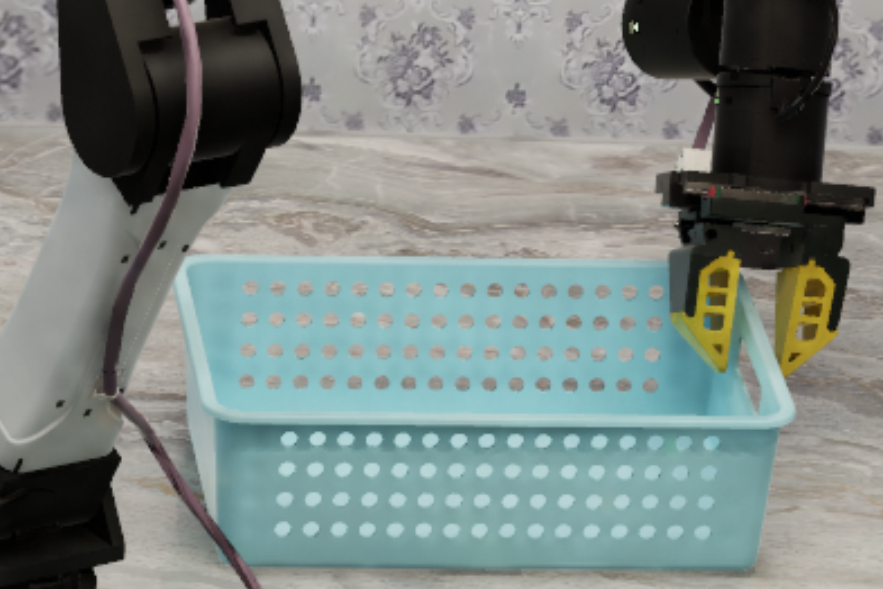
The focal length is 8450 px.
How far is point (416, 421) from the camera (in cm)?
413.8
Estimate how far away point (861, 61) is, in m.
4.771
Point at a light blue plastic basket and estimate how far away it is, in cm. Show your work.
Location: (315, 497)
Edges: (186, 410), (794, 415)
Apparent size = √((794 − 186)² + (415 − 410)²) = 608 px
Physical size ≈ 30.1 cm
Depth = focal length × physical size / apparent size = 8450 × 30.1 / 608 = 418.3 cm
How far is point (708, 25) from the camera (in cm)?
432.0
